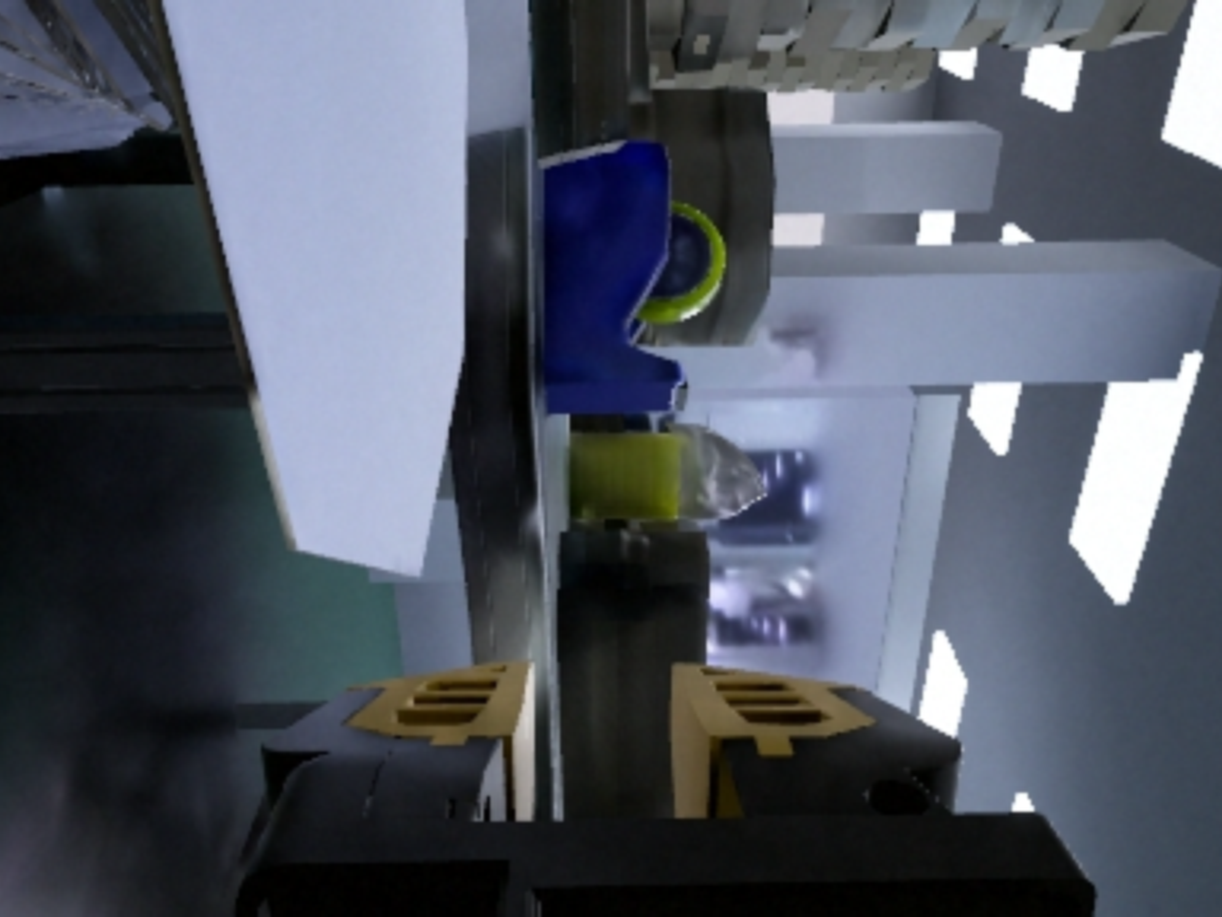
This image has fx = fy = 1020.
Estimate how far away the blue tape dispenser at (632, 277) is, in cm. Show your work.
Physical size ~ 13.6 cm
Edges: (544, 277), (722, 277)
Apparent size = 722 - 544 = 178 px
Distance = focal length * physical size / apparent size = 1020 * 13.6 / 178 = 77.9 cm
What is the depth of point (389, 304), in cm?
30.2
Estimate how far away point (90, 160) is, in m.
1.327
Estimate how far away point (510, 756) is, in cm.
11.1
